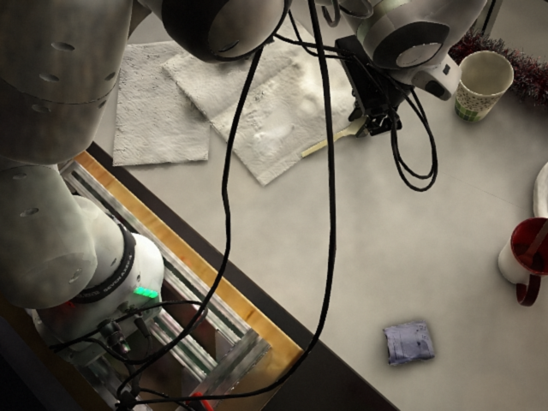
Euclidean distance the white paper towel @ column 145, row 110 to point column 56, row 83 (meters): 0.694
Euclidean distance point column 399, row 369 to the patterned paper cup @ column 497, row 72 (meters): 0.530
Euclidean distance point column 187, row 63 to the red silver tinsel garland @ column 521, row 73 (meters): 0.637
